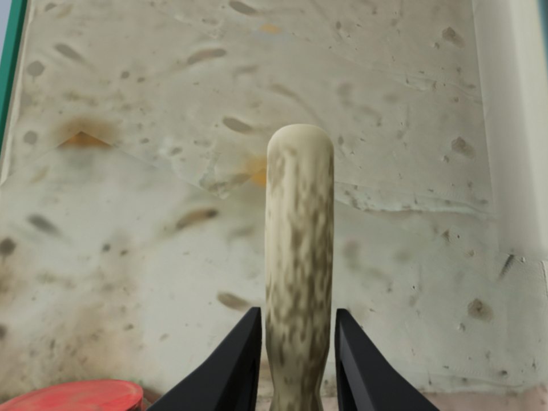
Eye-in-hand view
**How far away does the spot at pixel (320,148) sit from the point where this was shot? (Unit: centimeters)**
10.1 cm

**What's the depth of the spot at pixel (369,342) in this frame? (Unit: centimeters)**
7.9 cm

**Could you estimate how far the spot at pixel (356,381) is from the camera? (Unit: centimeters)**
7.0 cm

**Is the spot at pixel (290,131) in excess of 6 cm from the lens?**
yes

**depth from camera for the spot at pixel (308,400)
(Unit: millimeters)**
89 mm

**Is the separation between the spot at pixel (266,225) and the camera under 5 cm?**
no

